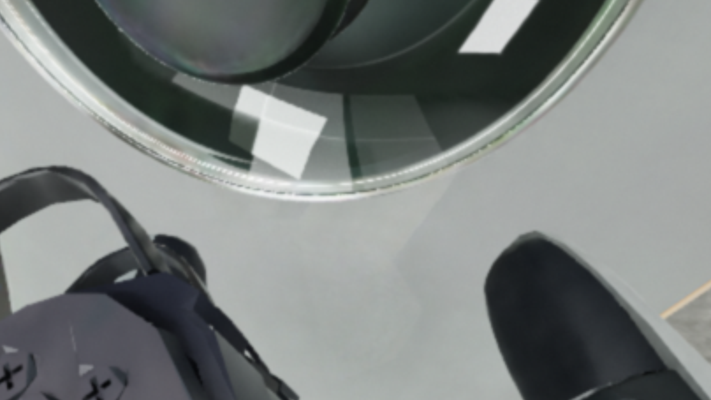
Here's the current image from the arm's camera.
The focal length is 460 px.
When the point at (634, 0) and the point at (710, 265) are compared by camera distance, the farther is the point at (710, 265).
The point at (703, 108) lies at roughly 30 centimetres from the camera.
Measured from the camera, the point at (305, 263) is 43 centimetres away.
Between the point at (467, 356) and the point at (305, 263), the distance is 20 centimetres.
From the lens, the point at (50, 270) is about 48 centimetres away.
